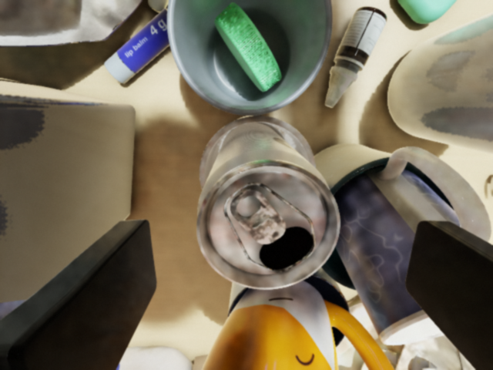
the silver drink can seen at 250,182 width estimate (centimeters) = 5.9
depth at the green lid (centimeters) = 15.6
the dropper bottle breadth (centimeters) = 2.5
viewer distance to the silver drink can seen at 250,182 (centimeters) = 8.9
